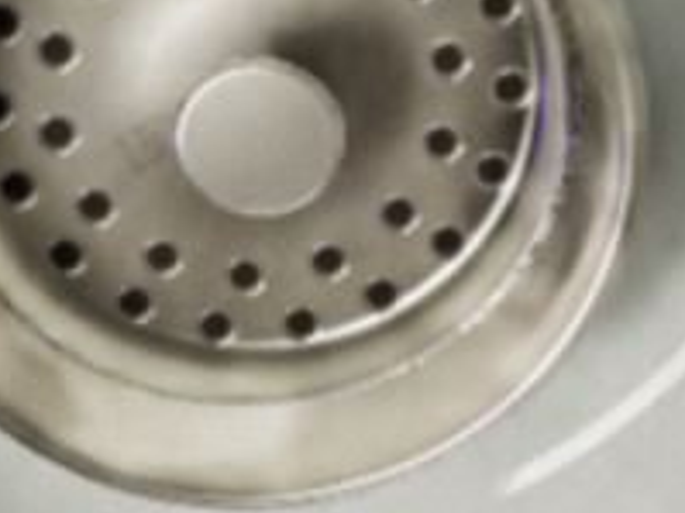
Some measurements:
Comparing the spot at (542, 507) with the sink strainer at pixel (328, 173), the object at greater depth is the spot at (542, 507).
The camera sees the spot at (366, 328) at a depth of 0.257 m.
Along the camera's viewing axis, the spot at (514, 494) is 0.272 m out.
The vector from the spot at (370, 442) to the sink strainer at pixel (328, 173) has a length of 0.031 m.
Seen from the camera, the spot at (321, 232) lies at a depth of 0.253 m.
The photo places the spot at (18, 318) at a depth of 0.247 m.
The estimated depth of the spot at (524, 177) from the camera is 0.250 m.
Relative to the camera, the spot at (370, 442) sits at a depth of 0.244 m.
